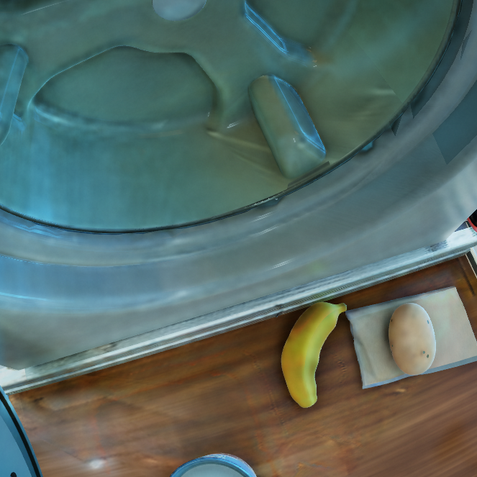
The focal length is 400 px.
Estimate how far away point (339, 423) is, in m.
0.307
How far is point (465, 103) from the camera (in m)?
0.170
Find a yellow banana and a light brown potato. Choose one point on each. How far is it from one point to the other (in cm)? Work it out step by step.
Yellow banana: pixel (309, 334), depth ≈ 30.0 cm
Light brown potato: pixel (416, 325), depth ≈ 29.5 cm
Gap across the image ≈ 8.7 cm
Depth gap = 30.0 − 29.5 = 0.5 cm
Distance = √(gap across the image² + depth gap²) = √(8.7² + 0.5²) = 8.7 cm
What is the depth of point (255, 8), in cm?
19.4
